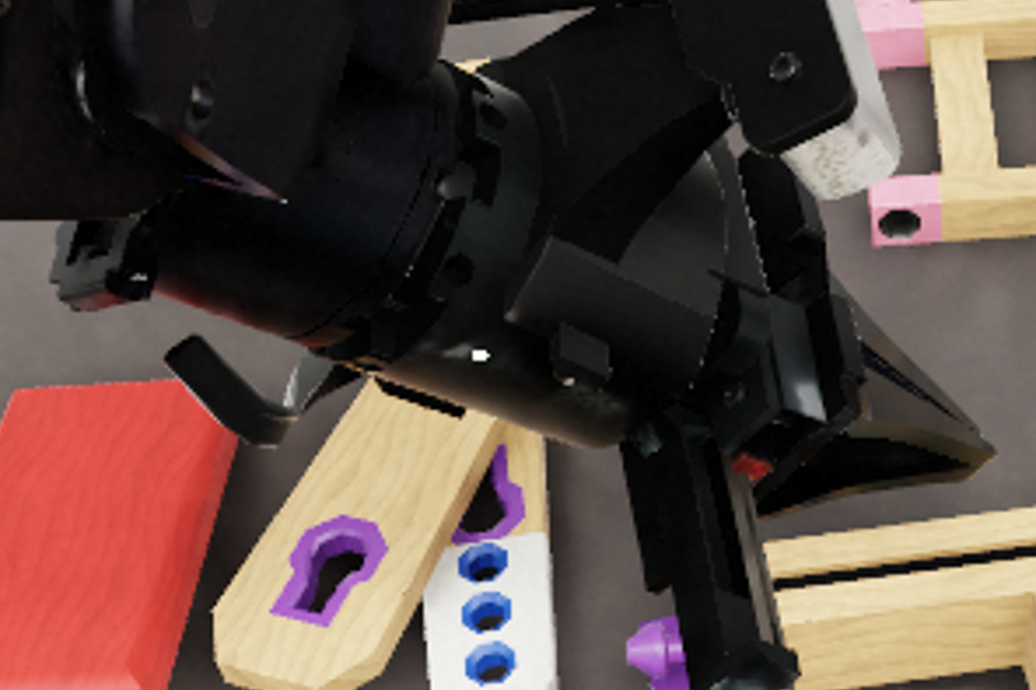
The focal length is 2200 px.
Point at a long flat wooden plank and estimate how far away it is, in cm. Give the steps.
Pixel: (456, 660)
Edge pixels: (430, 580), (549, 574)
Size in the image = √((549 - 430)² + (580 - 574)²) = 119 px
Actual size ≈ 3.1 cm
Depth = focal length × actual size / size in the image = 2200 × 3.1 / 119 = 57.3 cm
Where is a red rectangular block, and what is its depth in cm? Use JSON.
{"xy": [110, 502], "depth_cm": 57.2}
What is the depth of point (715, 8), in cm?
36.6
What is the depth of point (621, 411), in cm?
40.2
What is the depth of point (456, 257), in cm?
37.5
